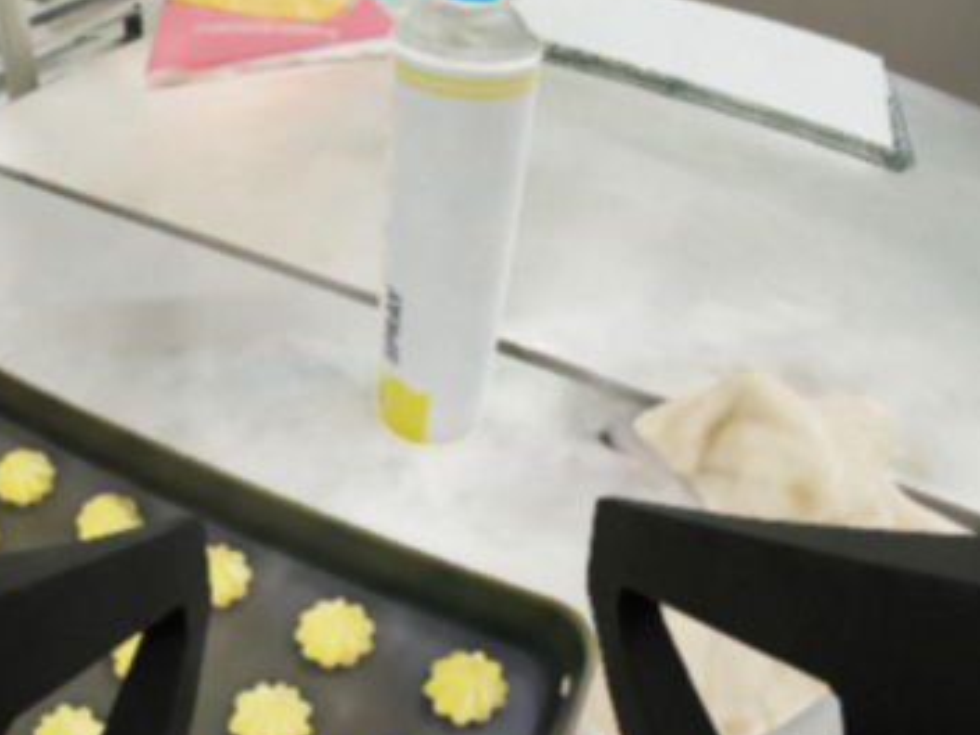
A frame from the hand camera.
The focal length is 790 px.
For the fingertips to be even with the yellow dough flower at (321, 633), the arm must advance 190 millimetres.
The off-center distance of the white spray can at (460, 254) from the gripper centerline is 35 millimetres to the right.
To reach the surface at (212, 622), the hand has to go left.
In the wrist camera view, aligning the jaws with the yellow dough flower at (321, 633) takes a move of 27 millimetres to the left and 153 millimetres down.
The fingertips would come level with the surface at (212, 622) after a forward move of 207 millimetres.
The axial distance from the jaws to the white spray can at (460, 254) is 261 millimetres.
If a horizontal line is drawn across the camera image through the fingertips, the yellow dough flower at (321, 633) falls below it.
